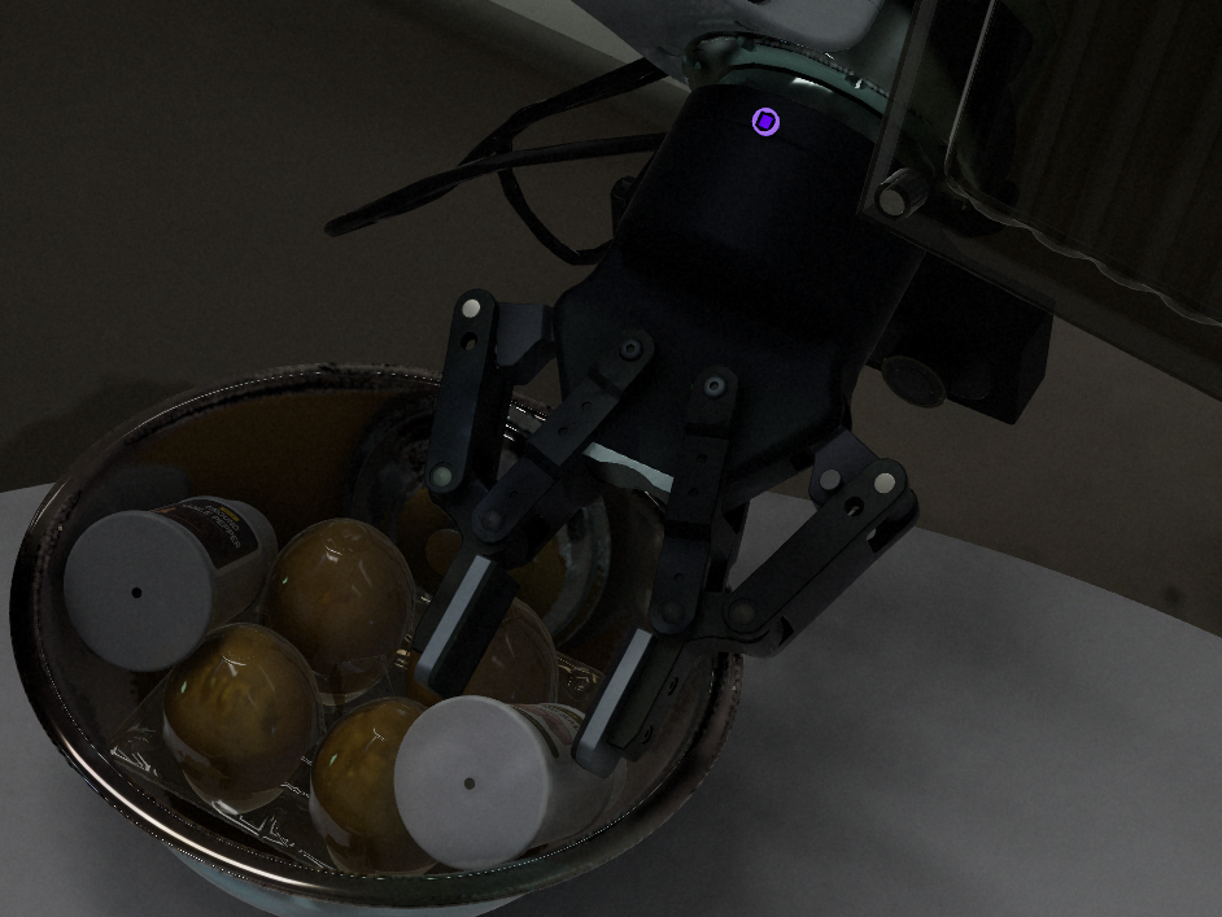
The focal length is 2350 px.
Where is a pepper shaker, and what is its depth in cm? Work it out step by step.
Position in the image: (173, 571)
Opposite edges: (158, 508), (188, 655)
Size in pixels = sqrt((188 - 158)^2 + (655 - 508)^2) = 150 px
True size ≈ 4.2 cm
Distance from the camera = focal length * true size / size in pixels = 2350 * 4.2 / 150 = 65.8 cm
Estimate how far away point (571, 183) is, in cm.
212.6
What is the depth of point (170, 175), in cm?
207.5
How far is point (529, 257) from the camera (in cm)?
204.8
